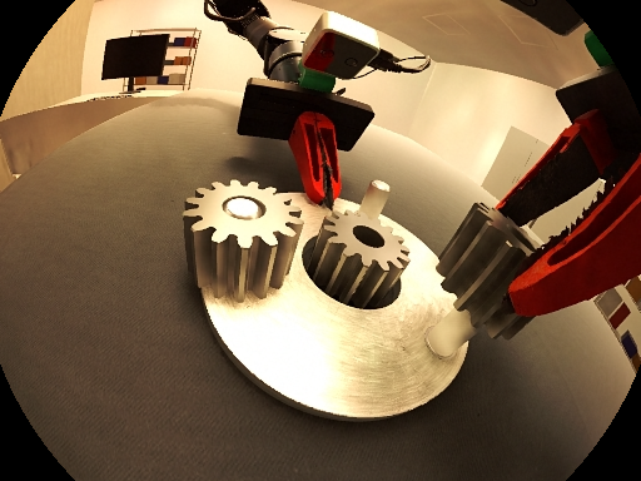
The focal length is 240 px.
What's the distance to the gear at pixel [486, 268] from the camera position? -> Around 52 millimeters.
The point at [262, 104] and the point at [264, 231]: which one is nearer to the camera? -> The point at [264, 231].
Report the depth value at the point at [575, 239]. -> Around 31 millimeters.
How far is the point at [367, 360] from the gear at pixel [486, 268]? -> Around 48 millimeters.
